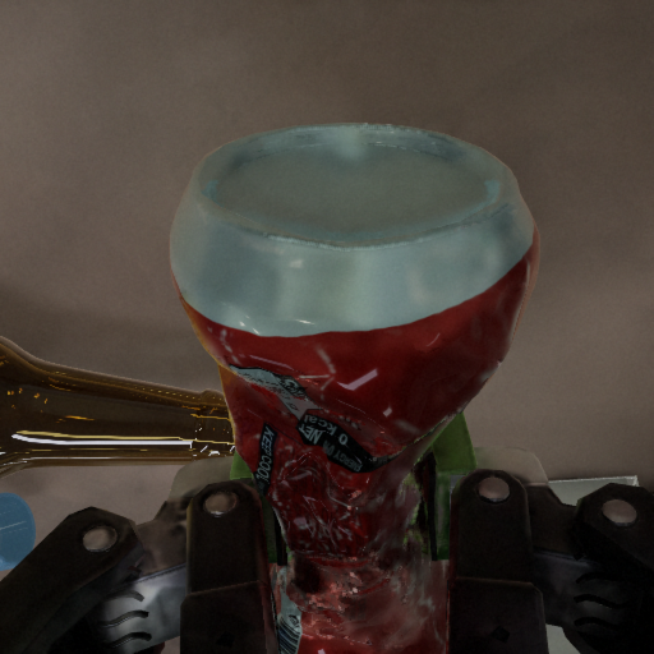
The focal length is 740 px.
Distance of the surface at (542, 202) from camera < 0.14 meters? Nope.
Depth to the surface at (313, 41), please. A rough figure will do. ~0.20 meters.
Estimate how far from the lens the surface at (130, 58) is. A rough figure will do. ~0.20 meters.
Determine the additional camera distance of the surface at (242, 494) over the surface at (236, 303). A rough figure will do. ~0.04 meters.
Is the camera more than 0.2 meters away from the surface at (176, 574)? Nope.
If you stretched a string from the surface at (242, 494) straight to the surface at (592, 63), how long would it be? A rough figure will do. ~0.15 meters.
Kindly provide the distance between the surface at (313, 41) and the surface at (176, 574). A rough figure will do. ~0.14 meters.
Estimate how far the surface at (130, 58) lies from the surface at (236, 303) in the physical scene. A rough figure will do. ~0.14 meters.
